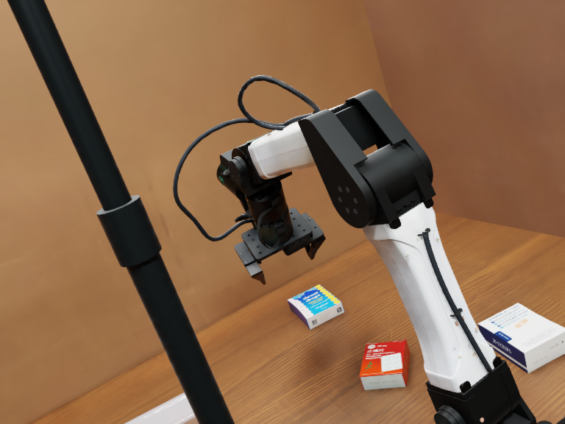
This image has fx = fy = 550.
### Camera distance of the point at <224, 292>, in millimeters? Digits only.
1273

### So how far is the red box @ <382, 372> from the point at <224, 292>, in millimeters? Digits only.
504

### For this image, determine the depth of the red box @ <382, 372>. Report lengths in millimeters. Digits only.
866

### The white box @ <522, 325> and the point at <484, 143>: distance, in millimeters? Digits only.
483

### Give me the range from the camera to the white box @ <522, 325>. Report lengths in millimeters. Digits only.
849

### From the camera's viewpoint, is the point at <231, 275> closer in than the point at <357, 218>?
no

